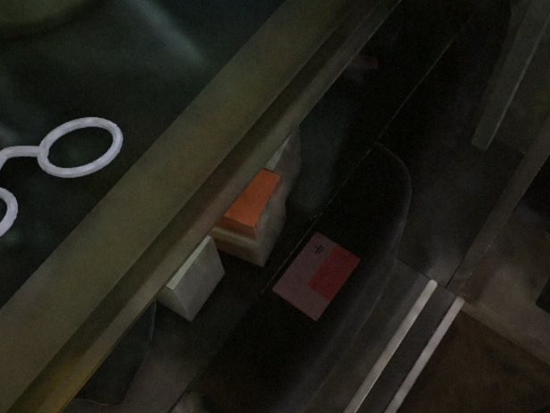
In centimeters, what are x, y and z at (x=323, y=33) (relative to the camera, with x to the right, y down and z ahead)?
(2.0, -7.1, 26.1)

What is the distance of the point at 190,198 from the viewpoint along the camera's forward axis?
0.231m

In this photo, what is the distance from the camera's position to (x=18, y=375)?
0.673 feet

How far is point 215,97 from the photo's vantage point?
250 millimetres

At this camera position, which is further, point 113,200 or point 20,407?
point 113,200

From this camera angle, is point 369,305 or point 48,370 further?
point 369,305

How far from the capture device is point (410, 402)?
846mm

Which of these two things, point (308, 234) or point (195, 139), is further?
point (308, 234)

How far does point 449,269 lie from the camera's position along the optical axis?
869mm

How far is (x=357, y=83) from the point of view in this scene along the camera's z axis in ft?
1.710

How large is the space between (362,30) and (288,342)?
27.3cm

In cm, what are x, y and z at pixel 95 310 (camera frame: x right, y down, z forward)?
(-6.1, 3.5, 21.5)

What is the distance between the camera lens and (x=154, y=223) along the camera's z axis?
0.227 metres

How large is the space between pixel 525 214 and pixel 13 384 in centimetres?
79.5

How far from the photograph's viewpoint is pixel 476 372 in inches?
33.83

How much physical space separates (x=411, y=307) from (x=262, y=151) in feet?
2.089

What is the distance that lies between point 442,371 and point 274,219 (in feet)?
1.750
